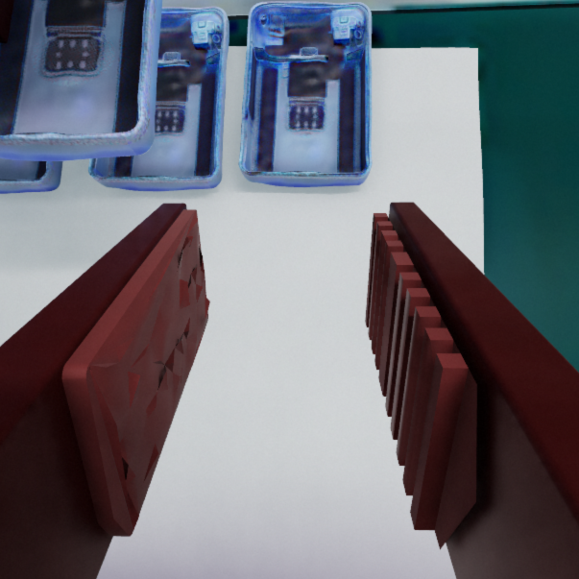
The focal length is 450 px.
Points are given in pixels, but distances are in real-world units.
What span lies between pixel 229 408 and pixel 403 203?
0.531ft

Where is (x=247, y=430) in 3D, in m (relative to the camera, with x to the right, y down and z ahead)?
(-0.019, 0.065, 0.209)

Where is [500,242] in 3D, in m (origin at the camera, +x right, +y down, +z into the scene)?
(0.107, -0.024, 0.232)

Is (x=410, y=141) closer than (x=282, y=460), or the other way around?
(x=282, y=460)

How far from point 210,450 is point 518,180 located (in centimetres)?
20.6

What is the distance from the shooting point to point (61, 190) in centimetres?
23.6

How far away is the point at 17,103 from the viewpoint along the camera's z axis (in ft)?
0.500

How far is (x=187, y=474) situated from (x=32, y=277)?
0.408 feet

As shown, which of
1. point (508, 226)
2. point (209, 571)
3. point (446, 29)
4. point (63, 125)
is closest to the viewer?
point (63, 125)

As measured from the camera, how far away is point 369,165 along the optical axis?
0.713 ft

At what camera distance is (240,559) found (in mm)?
197

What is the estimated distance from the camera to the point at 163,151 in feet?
0.782

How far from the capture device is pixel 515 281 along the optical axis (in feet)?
0.746

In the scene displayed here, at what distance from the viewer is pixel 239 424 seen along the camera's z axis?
209mm

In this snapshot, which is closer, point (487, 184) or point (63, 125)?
point (63, 125)

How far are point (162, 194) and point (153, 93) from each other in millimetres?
93

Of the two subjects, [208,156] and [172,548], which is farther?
[208,156]

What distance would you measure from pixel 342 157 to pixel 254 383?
0.122 meters

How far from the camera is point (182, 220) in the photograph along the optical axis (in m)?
0.068

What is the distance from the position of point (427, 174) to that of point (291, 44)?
0.340 feet

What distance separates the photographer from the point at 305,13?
244mm

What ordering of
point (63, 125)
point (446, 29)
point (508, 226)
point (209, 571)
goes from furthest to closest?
point (446, 29) > point (508, 226) > point (209, 571) > point (63, 125)

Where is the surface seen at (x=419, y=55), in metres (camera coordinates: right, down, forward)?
(0.071, -0.128, 0.250)
